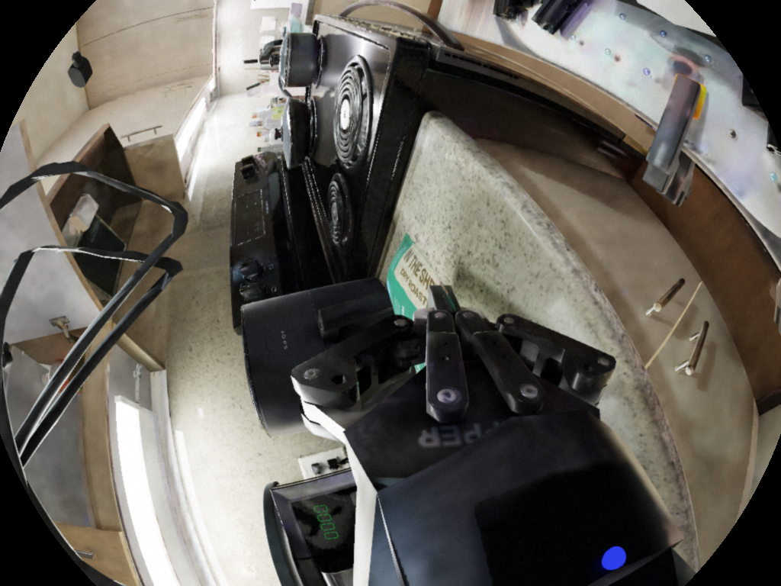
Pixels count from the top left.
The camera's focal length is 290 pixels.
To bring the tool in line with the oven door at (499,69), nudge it right.
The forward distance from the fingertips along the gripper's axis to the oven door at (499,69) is 24.4 centimetres.
